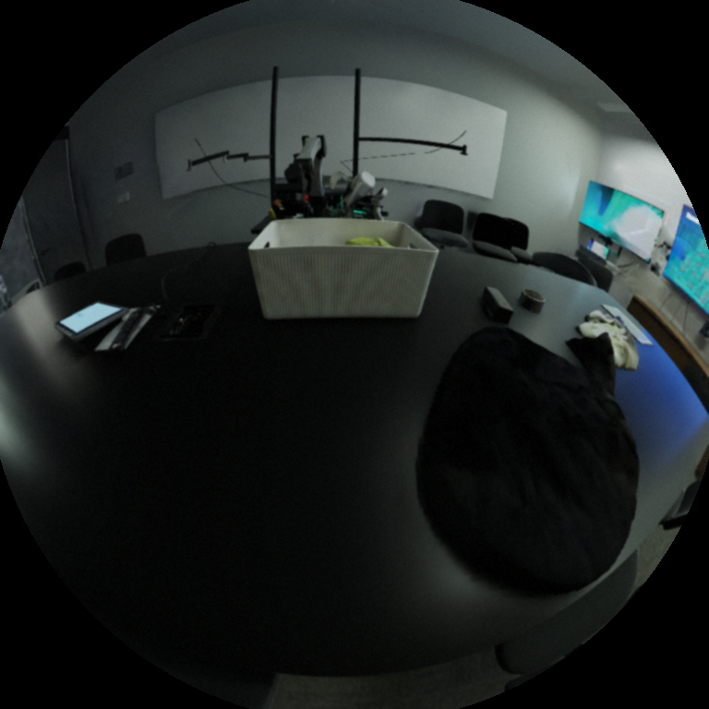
* **closer: the white vr headset near x=354, y=186 or the white box near x=352, y=279:** the white box
* **the black cloth near x=567, y=502 camera range:** 206mm
* **the small box near x=498, y=304 ↔ the black cloth near x=567, y=502 distance:** 508mm
* **pixel x=265, y=235 z-depth:** 550mm
* **the tablet near x=92, y=318 distance to camera:** 431mm
